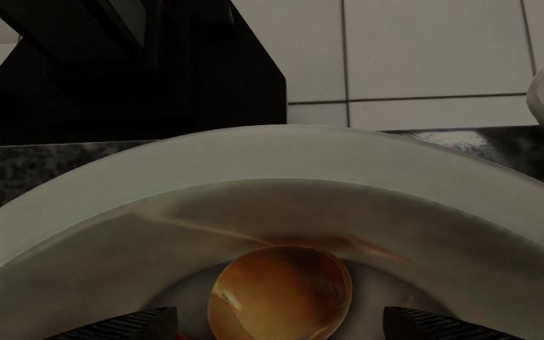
Do I correct left or right to get aligned with the spot at 212,257?
Left.
How much approach distance remains between the fingertips and the spot at 535,95 (m)? A rough figure will do.
0.01 m.
Which way to the spot at 535,95 from the tool tip, left or right?
Right.
In the direction the gripper is pointing, how far off is the spot at 207,323 (m)? A rough figure will do.
0.02 m.
to reach the spot at 207,323 do the jaws go right?
No.
